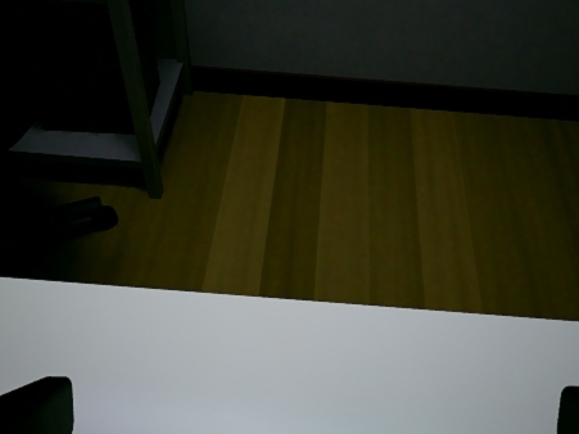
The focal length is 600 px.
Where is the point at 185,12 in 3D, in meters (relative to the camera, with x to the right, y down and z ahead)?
(-0.268, -0.528, 1.538)

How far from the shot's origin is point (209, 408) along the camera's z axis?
37.0 centimetres

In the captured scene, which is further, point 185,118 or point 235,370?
point 185,118

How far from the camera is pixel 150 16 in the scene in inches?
61.53

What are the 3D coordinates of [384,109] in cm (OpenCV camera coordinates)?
(27.0, -30.5, 169.8)

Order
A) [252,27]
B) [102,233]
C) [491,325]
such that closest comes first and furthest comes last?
[491,325]
[102,233]
[252,27]

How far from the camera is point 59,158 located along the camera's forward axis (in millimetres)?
1393

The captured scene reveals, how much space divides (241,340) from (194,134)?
1263mm

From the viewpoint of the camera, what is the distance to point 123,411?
1.205 feet

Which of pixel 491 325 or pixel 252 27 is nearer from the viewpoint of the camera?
pixel 491 325

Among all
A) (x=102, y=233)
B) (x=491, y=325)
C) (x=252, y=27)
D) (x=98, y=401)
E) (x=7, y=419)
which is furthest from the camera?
(x=252, y=27)

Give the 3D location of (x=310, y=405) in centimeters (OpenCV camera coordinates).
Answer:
(1.3, 11.7, 37.4)

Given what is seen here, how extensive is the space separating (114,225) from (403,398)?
1.12 metres

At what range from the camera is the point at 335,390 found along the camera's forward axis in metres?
0.38

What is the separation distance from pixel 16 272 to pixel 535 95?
4.568 ft

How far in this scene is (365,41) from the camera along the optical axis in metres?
1.57

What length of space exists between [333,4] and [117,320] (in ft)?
4.15

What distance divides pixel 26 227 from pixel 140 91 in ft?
1.23

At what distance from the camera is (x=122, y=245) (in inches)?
53.42

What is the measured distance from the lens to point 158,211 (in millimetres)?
1427

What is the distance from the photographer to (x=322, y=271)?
4.362ft

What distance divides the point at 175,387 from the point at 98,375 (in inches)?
1.98
